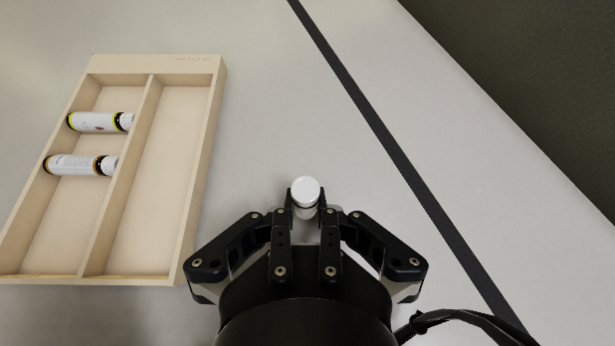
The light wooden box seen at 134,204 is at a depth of 23.3 cm.
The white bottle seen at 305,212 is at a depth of 18.6 cm.
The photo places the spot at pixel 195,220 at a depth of 22.0 cm.
